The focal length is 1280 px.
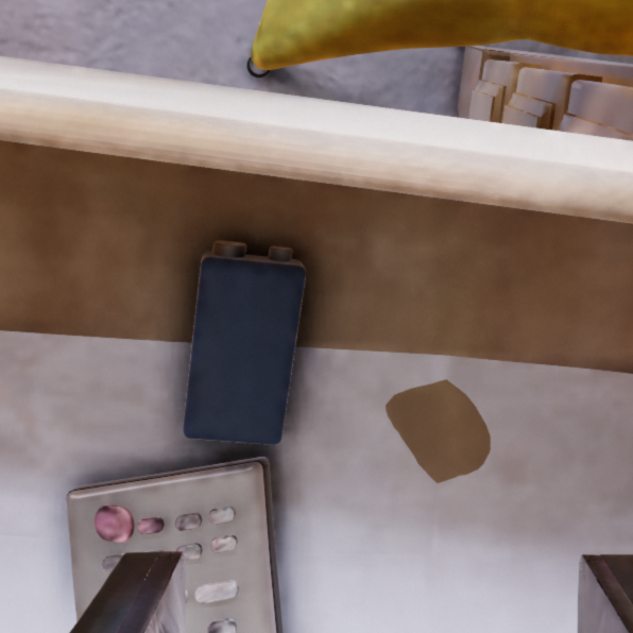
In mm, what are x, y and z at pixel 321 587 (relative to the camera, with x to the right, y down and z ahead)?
(1, 71, 339)

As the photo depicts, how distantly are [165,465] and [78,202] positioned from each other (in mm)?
70

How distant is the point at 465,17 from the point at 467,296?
13.4cm

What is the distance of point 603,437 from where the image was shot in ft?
1.075

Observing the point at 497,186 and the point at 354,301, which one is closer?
the point at 497,186

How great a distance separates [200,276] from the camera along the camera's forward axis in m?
0.312

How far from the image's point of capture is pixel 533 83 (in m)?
0.586

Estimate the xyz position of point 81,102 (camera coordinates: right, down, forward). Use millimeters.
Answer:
(-39, -35, 213)

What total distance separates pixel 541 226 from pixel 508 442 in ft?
0.186

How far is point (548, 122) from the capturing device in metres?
0.517

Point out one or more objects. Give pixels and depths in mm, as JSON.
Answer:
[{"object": "block battery", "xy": [234, 312], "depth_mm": 312}]

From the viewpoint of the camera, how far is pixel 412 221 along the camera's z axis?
321 millimetres

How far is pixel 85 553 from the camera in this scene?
1.064 feet

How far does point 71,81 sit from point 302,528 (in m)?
0.135

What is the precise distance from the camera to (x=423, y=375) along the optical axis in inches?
12.95

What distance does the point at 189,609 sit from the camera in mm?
324

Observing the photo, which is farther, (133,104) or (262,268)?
(262,268)

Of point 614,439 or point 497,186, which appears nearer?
point 497,186
